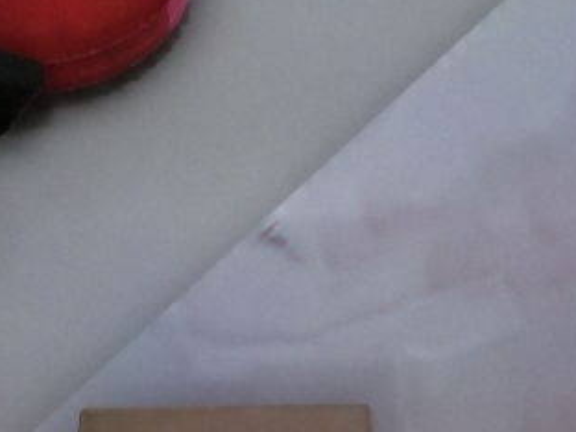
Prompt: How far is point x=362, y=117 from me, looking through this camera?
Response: 10.9 inches

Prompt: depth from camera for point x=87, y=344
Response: 9.7 inches

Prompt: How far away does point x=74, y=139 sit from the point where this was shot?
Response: 10.7 inches

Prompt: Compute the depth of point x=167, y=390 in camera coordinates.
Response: 9.5 inches

